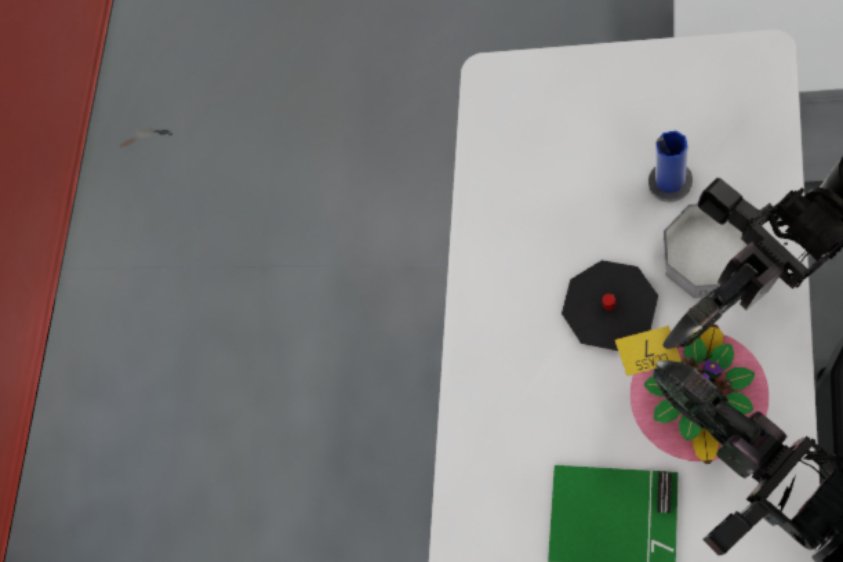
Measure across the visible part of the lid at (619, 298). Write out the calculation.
Real span ≈ 14.9 cm
Endpoints: (571, 328), (648, 281)
Span in pixels = √((648 - 571)² + (328 - 281)²) = 90 px
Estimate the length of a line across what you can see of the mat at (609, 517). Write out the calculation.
Real span ≈ 19.5 cm
Endpoints: (550, 514), (677, 522)
Span in pixels = √((677 - 550)² + (522 - 514)²) = 127 px
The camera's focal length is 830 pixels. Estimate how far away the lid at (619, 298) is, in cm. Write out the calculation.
Depth = focal length × real span / span in pixels = 830 × 14.9 / 90 = 137.4 cm
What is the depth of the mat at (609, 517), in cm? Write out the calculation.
Depth = focal length × real span / span in pixels = 830 × 19.5 / 127 = 127.4 cm
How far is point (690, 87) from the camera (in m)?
1.462
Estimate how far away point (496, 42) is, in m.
2.498
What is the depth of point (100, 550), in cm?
233.8
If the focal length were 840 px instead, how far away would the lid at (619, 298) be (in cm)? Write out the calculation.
Depth = focal length × real span / span in pixels = 840 × 14.9 / 90 = 139.1 cm
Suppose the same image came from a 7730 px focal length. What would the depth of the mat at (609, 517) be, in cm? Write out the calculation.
Depth = focal length × real span / span in pixels = 7730 × 19.5 / 127 = 1186.9 cm
